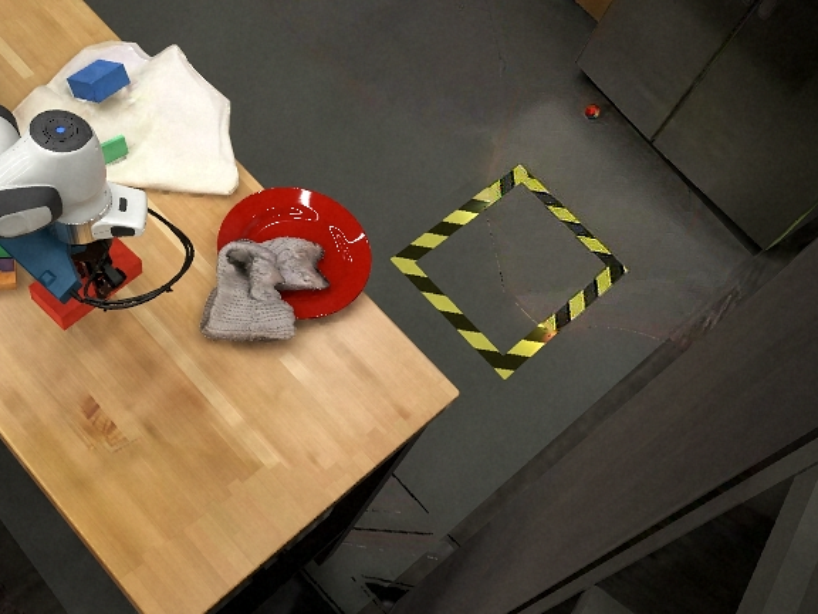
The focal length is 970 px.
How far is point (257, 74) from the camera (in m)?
3.119
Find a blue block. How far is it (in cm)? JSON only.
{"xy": [102, 83], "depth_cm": 164.0}
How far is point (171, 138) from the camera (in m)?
1.678
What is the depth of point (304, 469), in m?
1.448
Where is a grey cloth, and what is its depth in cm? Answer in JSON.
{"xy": [227, 311], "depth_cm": 151.7}
